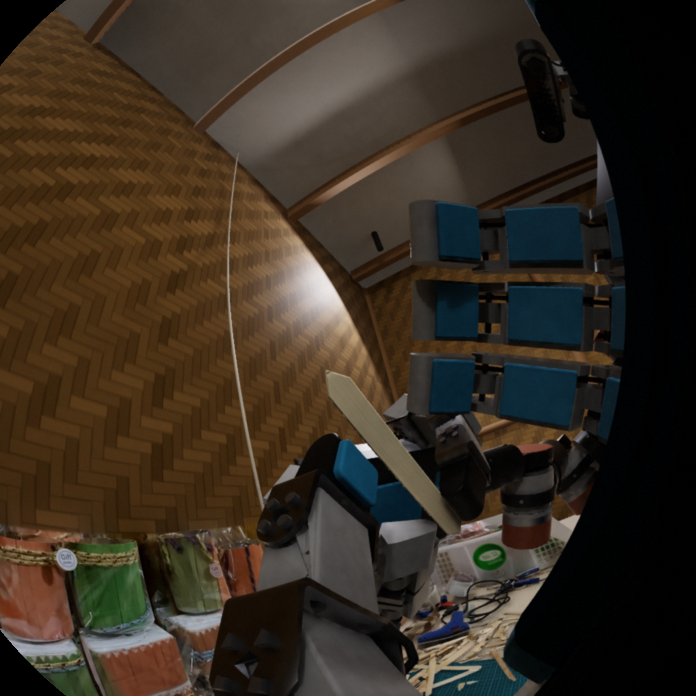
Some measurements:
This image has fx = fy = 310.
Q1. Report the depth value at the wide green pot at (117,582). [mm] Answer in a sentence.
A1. Its depth is about 207 millimeters.

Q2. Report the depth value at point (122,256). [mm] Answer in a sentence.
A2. Its depth is about 542 millimeters.

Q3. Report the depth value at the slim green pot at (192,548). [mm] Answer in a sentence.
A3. Its depth is about 345 millimeters.

